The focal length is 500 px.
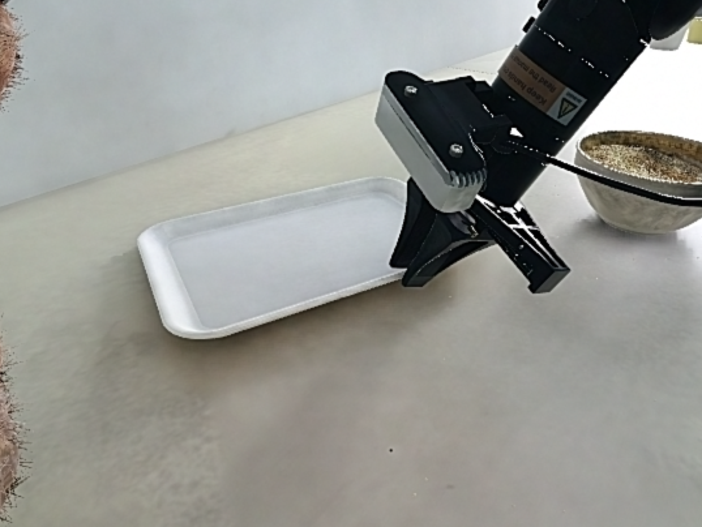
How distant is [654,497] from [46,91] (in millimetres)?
609

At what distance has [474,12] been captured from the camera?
110.8 centimetres

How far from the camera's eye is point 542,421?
276 mm

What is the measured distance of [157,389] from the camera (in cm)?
30.9

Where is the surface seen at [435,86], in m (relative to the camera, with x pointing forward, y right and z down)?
(0.260, 0.045, -0.094)

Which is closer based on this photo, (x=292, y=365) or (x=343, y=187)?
(x=292, y=365)

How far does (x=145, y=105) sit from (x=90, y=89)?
6.2 cm

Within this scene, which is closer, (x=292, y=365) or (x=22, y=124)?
(x=292, y=365)

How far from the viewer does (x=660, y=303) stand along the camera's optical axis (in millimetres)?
361

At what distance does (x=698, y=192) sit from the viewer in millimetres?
381

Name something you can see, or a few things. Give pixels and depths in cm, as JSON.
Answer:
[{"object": "white tray", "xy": [231, 294], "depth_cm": 37.0}]

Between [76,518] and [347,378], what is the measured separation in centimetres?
14.8

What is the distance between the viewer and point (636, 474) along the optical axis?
9.70 inches

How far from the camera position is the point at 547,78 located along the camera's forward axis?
0.252 meters

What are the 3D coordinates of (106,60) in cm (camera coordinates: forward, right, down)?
(55.8, -26.4, -22.1)

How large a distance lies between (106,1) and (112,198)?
0.210m

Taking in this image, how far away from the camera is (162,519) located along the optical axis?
240mm

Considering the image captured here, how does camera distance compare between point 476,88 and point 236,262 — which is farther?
point 236,262
